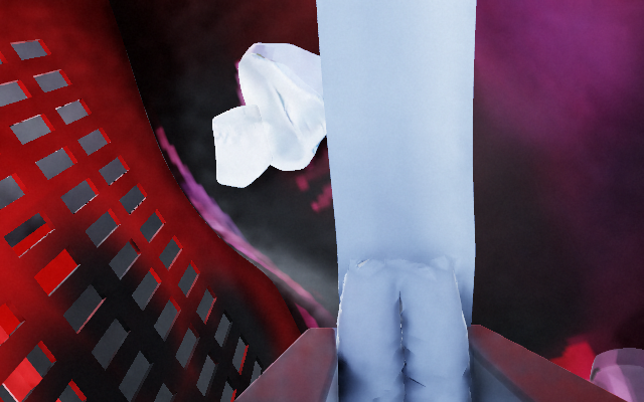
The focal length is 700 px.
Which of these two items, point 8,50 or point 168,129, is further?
point 168,129

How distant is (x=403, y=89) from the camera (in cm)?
9.3

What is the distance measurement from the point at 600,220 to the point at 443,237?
0.29 m

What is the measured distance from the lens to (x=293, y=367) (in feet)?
0.28

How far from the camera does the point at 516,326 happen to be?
15.48 inches

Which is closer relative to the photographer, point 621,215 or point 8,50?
point 621,215

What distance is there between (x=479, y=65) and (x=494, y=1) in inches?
1.49

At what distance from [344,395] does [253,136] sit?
0.32 metres

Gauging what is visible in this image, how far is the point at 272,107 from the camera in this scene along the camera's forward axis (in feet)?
1.31

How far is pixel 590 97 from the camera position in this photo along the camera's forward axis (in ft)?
1.21

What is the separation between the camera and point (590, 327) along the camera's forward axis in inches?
15.15

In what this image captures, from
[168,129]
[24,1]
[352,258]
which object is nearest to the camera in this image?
[352,258]

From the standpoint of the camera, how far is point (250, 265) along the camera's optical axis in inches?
22.67

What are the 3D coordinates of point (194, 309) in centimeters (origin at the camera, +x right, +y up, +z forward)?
(-8.1, -6.9, 44.7)

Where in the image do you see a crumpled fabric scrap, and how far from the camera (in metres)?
(290, 91), 0.383 metres

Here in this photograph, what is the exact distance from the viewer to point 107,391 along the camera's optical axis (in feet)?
1.07

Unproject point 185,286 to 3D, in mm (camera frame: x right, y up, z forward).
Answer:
(-158, -99, 811)
